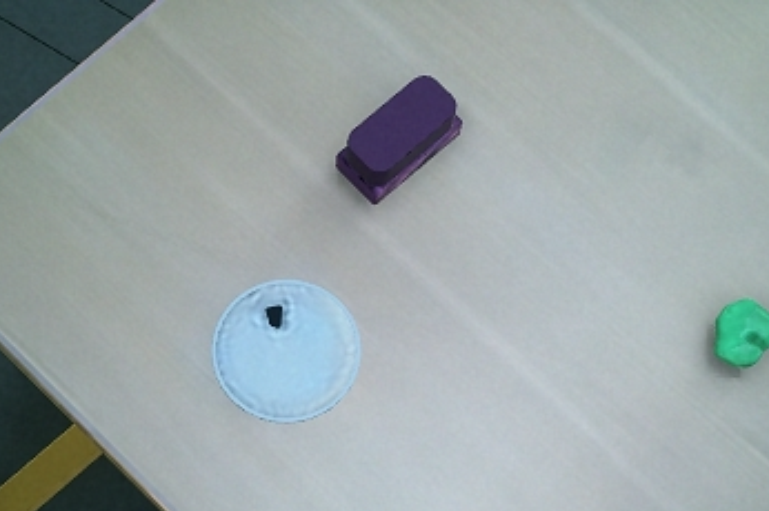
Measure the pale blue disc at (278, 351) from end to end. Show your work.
Actual size ≈ 7.1 cm
Edges: (216, 351), (355, 351)
Apparent size = 355 - 216 = 139 px
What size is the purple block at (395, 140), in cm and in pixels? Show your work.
Actual size ≈ 7.0 cm
Edges: (349, 180), (450, 94)
Apparent size = sqrt((450 - 349)^2 + (180 - 94)^2) = 133 px
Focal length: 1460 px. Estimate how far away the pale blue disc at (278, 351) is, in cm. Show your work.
Distance = focal length * actual size / apparent size = 1460 * 7.1 / 139 = 74.6 cm
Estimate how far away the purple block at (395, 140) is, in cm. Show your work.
Distance = focal length * actual size / apparent size = 1460 * 7.0 / 133 = 76.8 cm
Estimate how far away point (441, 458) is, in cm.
73.6
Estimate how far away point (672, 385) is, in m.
0.76
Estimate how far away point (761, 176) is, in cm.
79.5
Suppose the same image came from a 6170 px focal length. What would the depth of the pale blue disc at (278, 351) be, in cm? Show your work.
Distance = focal length * actual size / apparent size = 6170 * 7.1 / 139 = 315.2 cm
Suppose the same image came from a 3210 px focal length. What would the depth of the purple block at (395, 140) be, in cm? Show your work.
Distance = focal length * actual size / apparent size = 3210 * 7.0 / 133 = 168.9 cm
